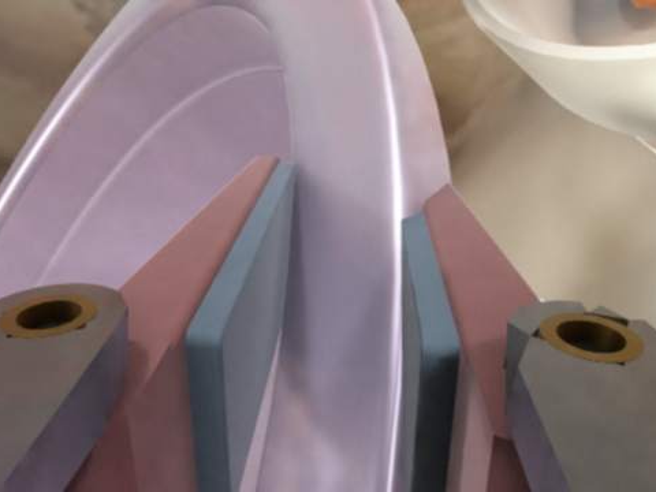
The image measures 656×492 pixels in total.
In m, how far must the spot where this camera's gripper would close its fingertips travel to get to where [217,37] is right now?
0.159

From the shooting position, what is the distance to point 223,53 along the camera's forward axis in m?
0.249

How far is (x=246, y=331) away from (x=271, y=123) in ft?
0.767

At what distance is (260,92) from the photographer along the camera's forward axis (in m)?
0.261

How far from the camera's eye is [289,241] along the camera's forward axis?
95mm

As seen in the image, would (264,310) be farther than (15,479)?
Yes

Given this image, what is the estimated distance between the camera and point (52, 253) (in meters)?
0.365

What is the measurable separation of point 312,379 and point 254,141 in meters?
0.241

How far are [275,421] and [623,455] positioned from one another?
5.6 cm

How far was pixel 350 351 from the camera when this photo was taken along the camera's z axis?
0.072 metres

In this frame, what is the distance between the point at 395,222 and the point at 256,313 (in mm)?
22

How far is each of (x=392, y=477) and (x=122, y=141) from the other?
0.991 feet

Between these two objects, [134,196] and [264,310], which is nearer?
[264,310]

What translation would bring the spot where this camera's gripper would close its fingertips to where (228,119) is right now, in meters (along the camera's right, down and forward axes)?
(-0.051, -0.058, 0.191)

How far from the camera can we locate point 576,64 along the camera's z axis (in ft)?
0.741

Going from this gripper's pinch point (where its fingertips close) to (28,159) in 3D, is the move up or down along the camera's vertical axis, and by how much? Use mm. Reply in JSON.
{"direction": "up", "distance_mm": 44}

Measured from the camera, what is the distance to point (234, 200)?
80 millimetres

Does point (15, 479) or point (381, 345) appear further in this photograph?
point (381, 345)

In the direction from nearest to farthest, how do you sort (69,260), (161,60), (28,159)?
(161,60), (28,159), (69,260)

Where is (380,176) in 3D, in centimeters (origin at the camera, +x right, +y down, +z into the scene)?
(0.7, -0.9, 8.2)

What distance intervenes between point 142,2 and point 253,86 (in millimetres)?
58

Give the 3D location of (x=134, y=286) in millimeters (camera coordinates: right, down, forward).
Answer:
(-18, 4, 55)

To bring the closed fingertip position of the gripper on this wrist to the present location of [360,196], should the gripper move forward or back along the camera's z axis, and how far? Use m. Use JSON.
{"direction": "back", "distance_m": 0.021}

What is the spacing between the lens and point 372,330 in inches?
2.80

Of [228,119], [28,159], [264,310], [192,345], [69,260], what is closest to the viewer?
[192,345]

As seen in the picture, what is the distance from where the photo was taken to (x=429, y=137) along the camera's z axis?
0.090 meters

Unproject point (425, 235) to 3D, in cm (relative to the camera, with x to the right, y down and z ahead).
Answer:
(1.1, -0.1, 7.1)
